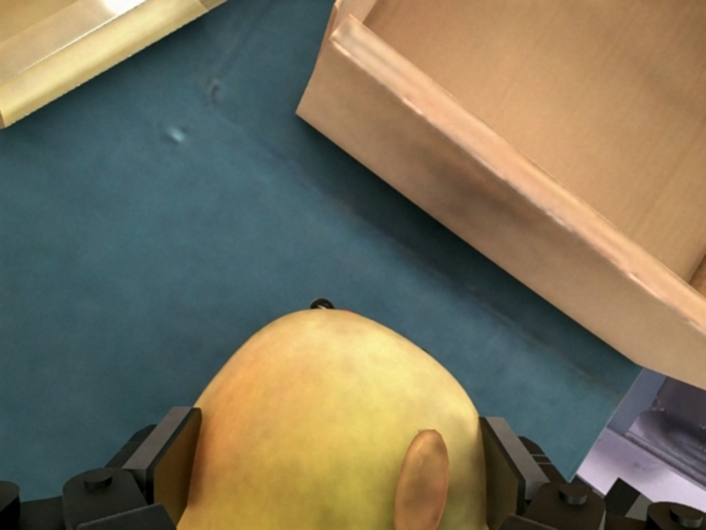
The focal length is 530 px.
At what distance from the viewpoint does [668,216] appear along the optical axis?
0.31 m

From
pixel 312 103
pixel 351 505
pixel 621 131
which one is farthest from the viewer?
pixel 621 131

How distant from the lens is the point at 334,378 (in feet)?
0.42

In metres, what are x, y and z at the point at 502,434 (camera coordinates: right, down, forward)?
(0.037, 0.042, 0.132)

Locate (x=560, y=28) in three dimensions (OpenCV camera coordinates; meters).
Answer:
(0.112, -0.128, 0.289)

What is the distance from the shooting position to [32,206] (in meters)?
0.25

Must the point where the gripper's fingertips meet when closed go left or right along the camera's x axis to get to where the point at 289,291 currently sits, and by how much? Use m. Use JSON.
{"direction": "left", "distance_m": 0.029}

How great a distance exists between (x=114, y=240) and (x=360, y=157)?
4.96 inches

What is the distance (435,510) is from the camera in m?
0.11

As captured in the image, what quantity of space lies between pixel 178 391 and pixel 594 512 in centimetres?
21.7

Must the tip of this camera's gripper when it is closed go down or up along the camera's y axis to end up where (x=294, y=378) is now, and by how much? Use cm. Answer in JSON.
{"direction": "up", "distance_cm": 2.2}

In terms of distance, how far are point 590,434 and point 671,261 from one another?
0.373 ft

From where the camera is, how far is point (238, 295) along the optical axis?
0.27m

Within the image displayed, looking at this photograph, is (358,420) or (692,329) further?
(692,329)

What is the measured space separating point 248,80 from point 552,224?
16.3 cm

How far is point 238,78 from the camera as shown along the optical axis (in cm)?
26.1

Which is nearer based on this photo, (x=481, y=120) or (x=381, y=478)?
(x=381, y=478)

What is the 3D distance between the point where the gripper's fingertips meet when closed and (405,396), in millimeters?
33

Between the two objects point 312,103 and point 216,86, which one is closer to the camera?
point 312,103

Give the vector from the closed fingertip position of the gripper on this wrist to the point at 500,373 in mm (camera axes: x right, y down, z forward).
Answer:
(88, 12, 155)

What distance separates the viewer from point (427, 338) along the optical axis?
0.961 ft

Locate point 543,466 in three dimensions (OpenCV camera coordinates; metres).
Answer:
(0.045, 0.047, 0.124)

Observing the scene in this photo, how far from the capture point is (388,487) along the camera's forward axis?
0.12 m

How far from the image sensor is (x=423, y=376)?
5.30 inches

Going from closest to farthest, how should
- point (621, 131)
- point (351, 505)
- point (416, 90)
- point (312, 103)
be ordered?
point (351, 505) < point (416, 90) < point (312, 103) < point (621, 131)

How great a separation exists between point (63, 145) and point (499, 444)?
230 millimetres

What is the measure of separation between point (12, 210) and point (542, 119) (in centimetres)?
27.0
